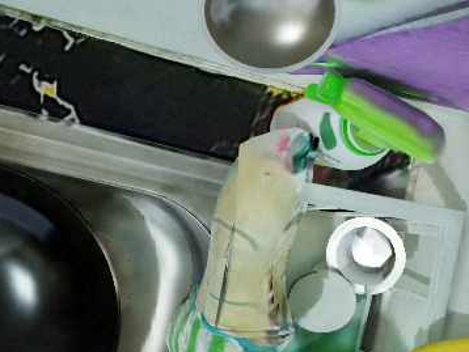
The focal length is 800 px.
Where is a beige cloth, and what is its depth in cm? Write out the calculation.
Position in the image: (279, 153)
Opposite edges: (241, 331), (270, 130)
Apparent size = √((270 - 241)² + (331 - 130)²) = 203 px
Actual size ≈ 15.0 cm
Depth = focal length × actual size / apparent size = 800 × 15.0 / 203 = 59.1 cm
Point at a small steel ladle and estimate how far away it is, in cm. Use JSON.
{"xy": [240, 9], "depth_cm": 29.8}
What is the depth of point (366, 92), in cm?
49.2
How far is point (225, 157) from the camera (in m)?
0.70
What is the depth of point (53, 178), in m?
0.80
